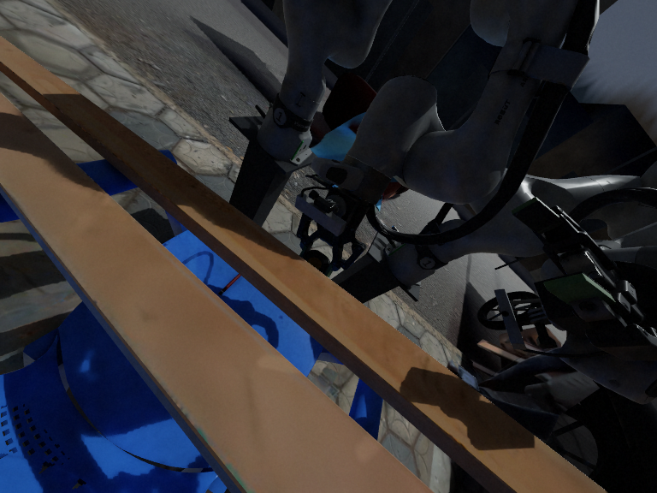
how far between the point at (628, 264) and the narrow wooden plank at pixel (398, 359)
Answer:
Around 26.2cm, point to point.
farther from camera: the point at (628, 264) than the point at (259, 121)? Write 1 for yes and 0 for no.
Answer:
0
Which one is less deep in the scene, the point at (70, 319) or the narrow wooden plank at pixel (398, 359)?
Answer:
The narrow wooden plank at pixel (398, 359) is nearer the lens.
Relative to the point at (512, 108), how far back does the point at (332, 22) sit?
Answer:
It's 17.6cm deeper.
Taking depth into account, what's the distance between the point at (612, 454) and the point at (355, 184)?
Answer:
I'd say 161.8cm.
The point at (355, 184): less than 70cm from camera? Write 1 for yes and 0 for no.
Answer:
1
